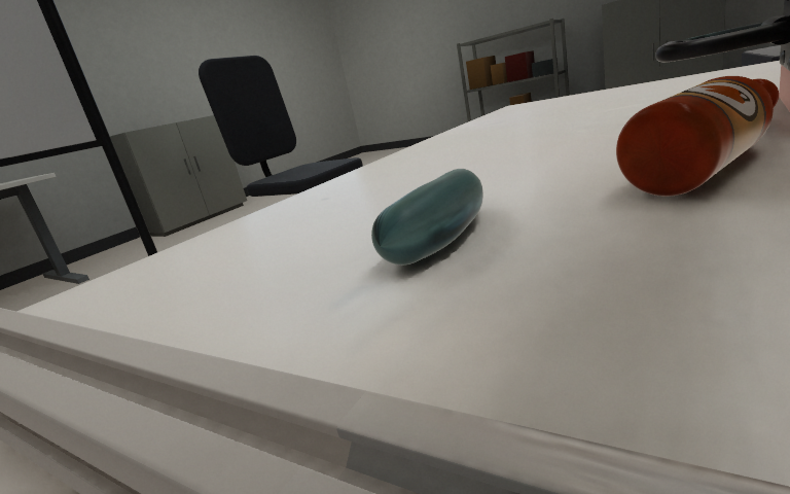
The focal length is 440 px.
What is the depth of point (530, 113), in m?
0.49
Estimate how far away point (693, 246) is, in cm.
11.9
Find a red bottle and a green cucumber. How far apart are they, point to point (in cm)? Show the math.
Red bottle: at (663, 165), depth ≈ 15.3 cm
Green cucumber: at (425, 220), depth ≈ 13.7 cm
Difference across the image ≈ 8.6 cm
Depth difference = 15.3 − 13.7 = 1.6 cm
Total distance = √(difference across the image² + depth difference²) = √(8.6² + 1.6²) = 8.7 cm
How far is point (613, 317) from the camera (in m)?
0.10
